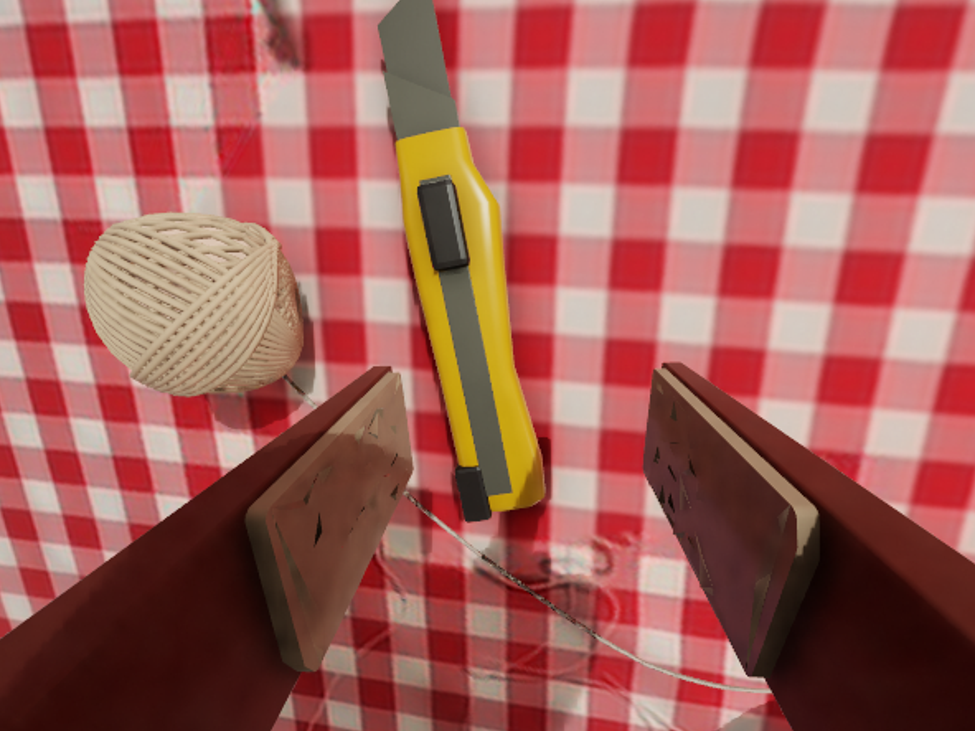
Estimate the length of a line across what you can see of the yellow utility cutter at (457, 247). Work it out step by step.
True size ≈ 3.0 cm
Edges: (411, 257), (502, 238)
Apparent size = √((502 − 411)² + (257 − 238)²) = 93 px
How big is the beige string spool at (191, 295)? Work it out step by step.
True size ≈ 5.0 cm
Edges: (184, 213), (201, 394)
Apparent size = √((201 − 184)² + (394 − 213)²) = 182 px
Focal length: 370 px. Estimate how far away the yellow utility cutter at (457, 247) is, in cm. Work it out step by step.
Depth = focal length × true size / apparent size = 370 × 3.0 / 93 = 11.9 cm
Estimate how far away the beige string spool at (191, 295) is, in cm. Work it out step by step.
Depth = focal length × true size / apparent size = 370 × 5.0 / 182 = 10.2 cm
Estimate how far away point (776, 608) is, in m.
0.035
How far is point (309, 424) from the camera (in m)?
0.048
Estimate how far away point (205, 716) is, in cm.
2.9
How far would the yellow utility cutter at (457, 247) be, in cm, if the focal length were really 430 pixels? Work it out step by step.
Depth = focal length × true size / apparent size = 430 × 3.0 / 93 = 13.9 cm
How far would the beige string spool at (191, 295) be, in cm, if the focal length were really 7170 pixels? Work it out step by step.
Depth = focal length × true size / apparent size = 7170 × 5.0 / 182 = 197.0 cm
